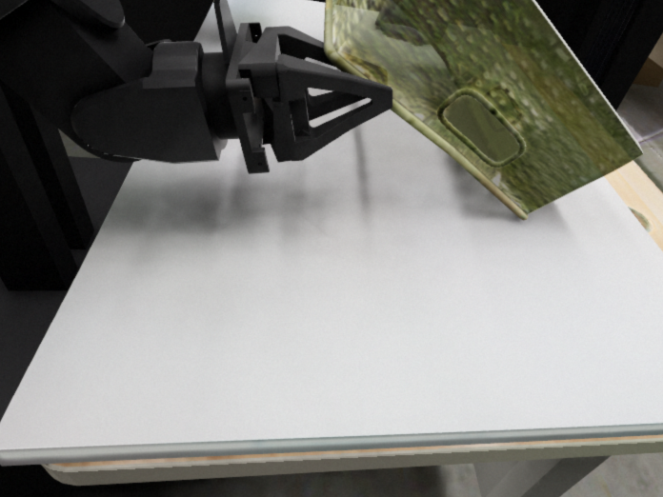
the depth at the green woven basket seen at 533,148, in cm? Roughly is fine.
Approximately 36 cm
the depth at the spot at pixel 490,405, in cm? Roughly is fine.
Approximately 28 cm
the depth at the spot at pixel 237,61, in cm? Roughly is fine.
Approximately 29 cm
